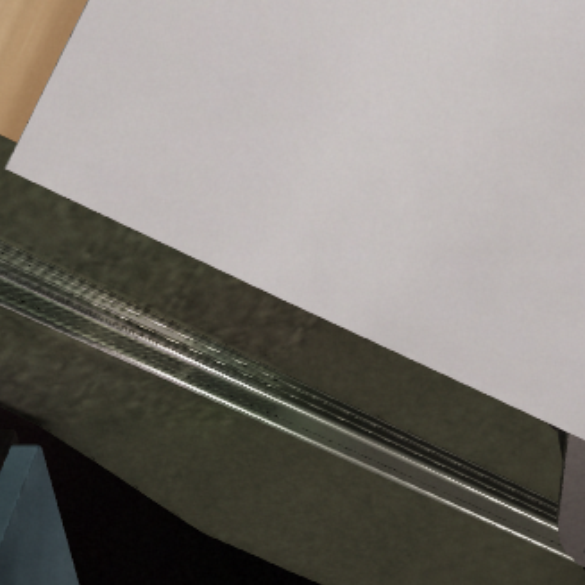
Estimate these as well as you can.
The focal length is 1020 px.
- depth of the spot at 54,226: 1.2 metres
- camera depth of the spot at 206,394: 1.3 metres
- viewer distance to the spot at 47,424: 1.4 metres
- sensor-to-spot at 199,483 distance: 1.5 metres
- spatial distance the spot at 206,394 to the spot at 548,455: 0.5 metres
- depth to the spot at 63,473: 1.4 metres
